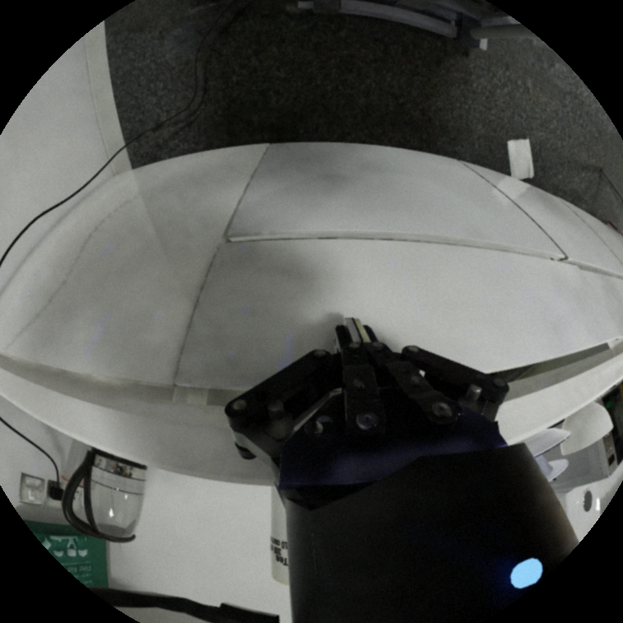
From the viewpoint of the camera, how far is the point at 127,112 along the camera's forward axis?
1.624 feet

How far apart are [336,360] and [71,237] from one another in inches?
22.43

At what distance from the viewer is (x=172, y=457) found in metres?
0.119

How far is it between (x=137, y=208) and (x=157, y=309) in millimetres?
302

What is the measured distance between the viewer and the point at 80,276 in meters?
0.233

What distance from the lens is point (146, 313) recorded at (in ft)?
0.639

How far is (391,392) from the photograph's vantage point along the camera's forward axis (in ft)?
0.288

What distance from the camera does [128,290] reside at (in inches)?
8.45

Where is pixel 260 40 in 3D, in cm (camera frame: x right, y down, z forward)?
(-15.3, -81.8, 40.0)

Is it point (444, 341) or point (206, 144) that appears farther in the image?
point (206, 144)

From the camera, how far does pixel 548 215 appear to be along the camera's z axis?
16.04 inches

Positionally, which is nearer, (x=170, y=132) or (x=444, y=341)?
(x=444, y=341)

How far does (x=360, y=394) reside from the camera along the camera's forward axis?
0.267 ft

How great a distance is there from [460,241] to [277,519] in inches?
15.00

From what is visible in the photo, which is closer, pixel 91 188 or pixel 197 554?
pixel 197 554

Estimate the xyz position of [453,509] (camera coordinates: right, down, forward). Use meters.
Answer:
(0.023, 0.031, 0.025)

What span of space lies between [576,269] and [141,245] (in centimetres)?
70.3
